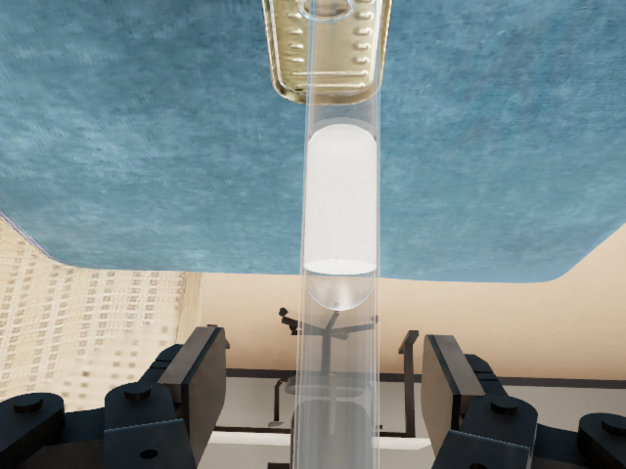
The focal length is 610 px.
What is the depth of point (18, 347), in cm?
81.1
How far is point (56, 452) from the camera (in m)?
0.11
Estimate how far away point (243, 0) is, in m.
0.37
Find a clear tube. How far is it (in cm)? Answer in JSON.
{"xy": [337, 220], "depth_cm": 15.0}
